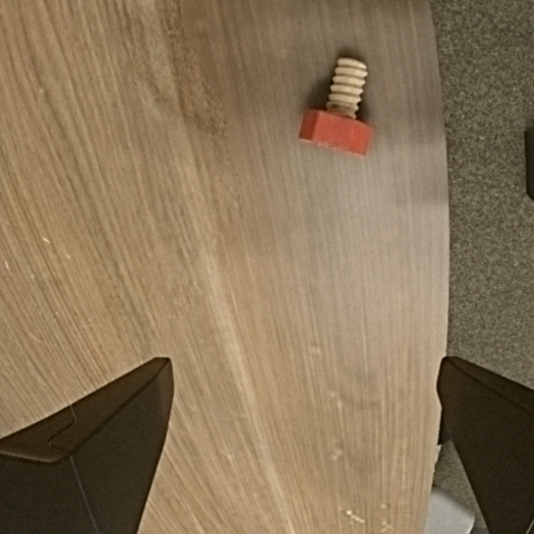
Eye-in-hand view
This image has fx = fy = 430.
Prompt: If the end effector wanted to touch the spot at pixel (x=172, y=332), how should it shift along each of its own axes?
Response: left: 2.7 inches; down: 2.0 inches; forward: 5.3 inches

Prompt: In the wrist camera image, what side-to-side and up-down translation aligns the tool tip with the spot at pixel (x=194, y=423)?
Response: left: 2.5 inches; down: 5.1 inches

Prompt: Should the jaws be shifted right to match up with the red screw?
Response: yes

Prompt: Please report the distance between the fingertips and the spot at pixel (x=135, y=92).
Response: 6.1 inches

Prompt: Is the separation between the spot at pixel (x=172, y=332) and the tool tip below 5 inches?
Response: no

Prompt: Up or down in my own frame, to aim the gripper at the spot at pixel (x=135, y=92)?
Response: up

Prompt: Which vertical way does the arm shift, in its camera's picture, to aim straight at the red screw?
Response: up

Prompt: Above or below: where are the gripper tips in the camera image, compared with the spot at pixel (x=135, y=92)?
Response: below

